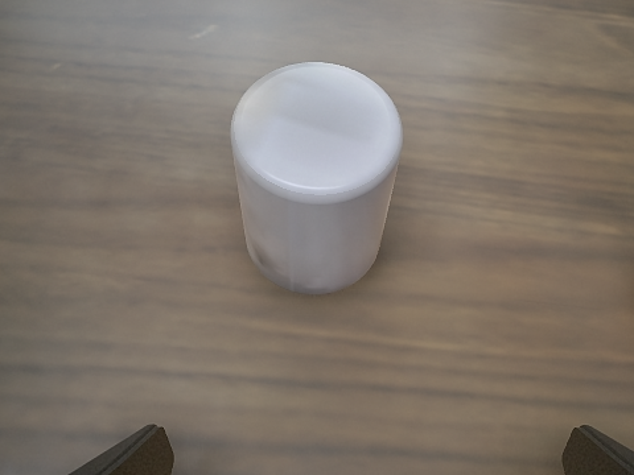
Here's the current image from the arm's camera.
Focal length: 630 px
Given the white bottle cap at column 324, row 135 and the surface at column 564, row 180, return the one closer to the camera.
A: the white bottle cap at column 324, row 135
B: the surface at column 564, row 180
A: the white bottle cap at column 324, row 135
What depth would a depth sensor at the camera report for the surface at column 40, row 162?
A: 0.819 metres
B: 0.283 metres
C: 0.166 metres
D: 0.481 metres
C: 0.166 metres
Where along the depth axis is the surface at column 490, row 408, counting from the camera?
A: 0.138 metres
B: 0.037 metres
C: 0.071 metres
A: 0.138 metres
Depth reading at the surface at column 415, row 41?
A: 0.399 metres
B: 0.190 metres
B: 0.190 metres
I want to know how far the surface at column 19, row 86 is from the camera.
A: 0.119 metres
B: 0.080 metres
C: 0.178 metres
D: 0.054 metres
C: 0.178 metres
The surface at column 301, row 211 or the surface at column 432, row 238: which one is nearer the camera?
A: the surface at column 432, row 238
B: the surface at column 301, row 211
B: the surface at column 301, row 211
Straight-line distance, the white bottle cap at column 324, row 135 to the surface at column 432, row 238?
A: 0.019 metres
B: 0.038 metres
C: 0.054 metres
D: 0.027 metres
C: 0.054 metres
